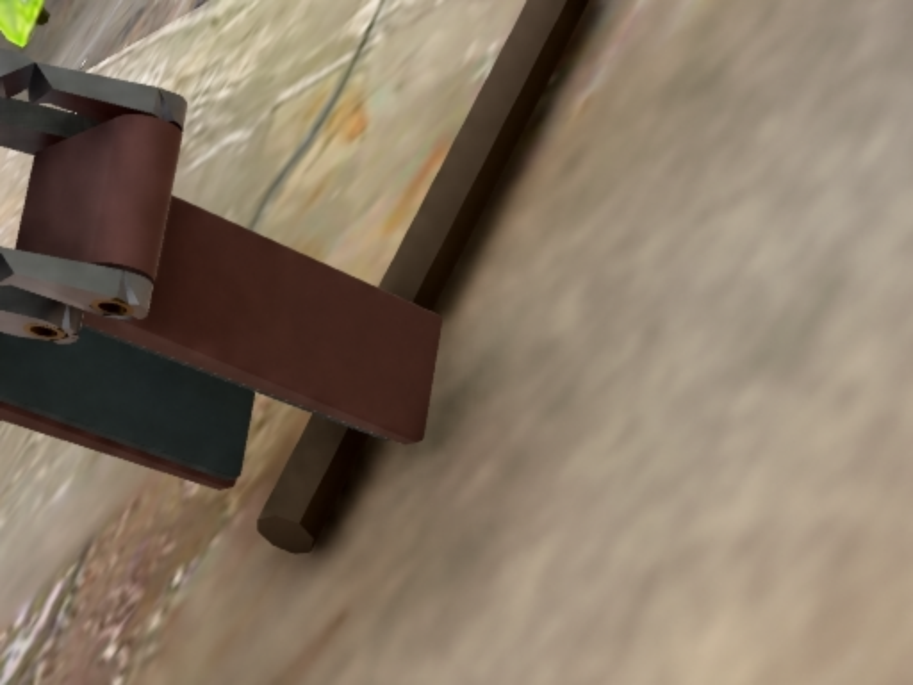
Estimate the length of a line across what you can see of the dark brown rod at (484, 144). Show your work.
Real span ≈ 1.0 cm
Edge pixels: (458, 131), (509, 157)
Apparent span = √((509 - 458)² + (157 - 131)²) = 57 px
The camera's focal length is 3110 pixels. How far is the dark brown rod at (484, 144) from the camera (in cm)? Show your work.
Depth = focal length × real span / apparent span = 3110 × 1.0 / 57 = 54.6 cm
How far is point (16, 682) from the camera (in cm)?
56.4
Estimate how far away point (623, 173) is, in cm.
49.1
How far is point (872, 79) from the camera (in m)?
0.441
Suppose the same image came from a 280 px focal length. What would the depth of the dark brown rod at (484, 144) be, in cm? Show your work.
Depth = focal length × real span / apparent span = 280 × 1.0 / 57 = 4.9 cm
